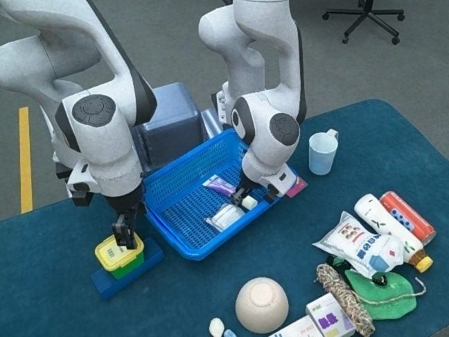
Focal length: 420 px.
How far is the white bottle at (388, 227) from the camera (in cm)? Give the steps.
True size: about 20.3 cm
Opposite edges: (360, 198), (420, 260)
Apparent size = sqrt((420 - 360)^2 + (260 - 198)^2) = 86 px
Distance from the camera = focal length * true size / apparent size = 420 * 20.3 / 86 = 99.1 cm
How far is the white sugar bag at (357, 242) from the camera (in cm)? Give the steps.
True size: about 17.1 cm
Opposite edges: (333, 228), (395, 266)
Apparent size = sqrt((395 - 333)^2 + (266 - 228)^2) = 73 px
Distance from the camera = focal length * true size / apparent size = 420 * 17.1 / 73 = 98.4 cm
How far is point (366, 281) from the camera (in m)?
0.965
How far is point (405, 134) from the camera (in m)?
1.337
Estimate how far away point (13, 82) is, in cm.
95.4
